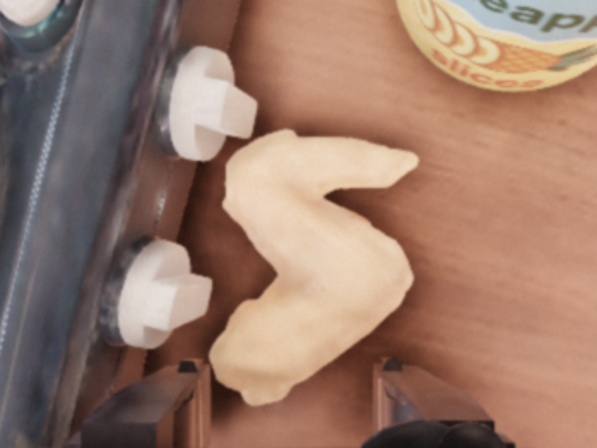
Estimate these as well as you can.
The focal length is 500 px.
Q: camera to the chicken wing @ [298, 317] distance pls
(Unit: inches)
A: Depth: 4.7 in.
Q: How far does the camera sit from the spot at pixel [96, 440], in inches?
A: Depth: 3.5 in.
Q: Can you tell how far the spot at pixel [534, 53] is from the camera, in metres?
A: Around 0.105 m.
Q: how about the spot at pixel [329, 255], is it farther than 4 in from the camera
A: yep
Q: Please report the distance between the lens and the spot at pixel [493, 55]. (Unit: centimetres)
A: About 11.1 cm from the camera.
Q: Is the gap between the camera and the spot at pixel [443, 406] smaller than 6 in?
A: yep
